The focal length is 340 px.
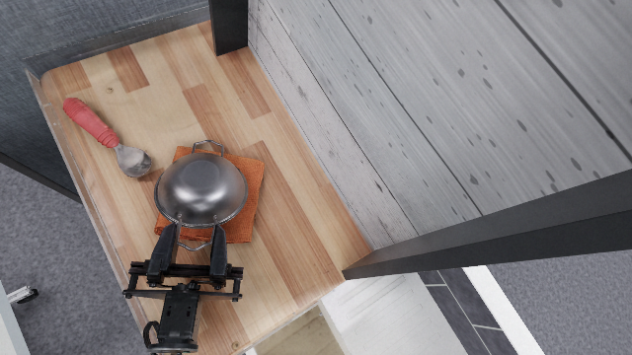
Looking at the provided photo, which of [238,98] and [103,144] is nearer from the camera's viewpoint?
[103,144]

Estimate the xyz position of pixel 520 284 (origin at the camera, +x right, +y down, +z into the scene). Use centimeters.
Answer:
(66.2, 34.6, 109.8)

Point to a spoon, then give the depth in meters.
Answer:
[132,160], 0.398 meters

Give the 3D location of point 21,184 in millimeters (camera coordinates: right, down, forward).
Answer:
(-792, 20, 913)

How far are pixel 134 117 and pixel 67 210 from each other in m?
0.69

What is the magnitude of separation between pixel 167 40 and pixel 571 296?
1.36 m

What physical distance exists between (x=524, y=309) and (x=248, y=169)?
3.548 feet

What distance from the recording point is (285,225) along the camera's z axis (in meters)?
0.41

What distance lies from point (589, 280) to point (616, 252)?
0.569 feet

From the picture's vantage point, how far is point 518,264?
111.9 cm

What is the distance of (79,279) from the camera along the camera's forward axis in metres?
0.87

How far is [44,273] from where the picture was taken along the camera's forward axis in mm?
860

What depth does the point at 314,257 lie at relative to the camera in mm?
404

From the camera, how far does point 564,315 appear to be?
3.587ft

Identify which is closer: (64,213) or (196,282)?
(196,282)

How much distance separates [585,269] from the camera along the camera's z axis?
45.66 inches

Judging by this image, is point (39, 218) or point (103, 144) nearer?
point (103, 144)

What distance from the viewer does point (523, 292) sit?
109.1 centimetres

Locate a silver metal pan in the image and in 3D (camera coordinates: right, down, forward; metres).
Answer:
(192, 194), at (-0.124, 0.017, 0.339)
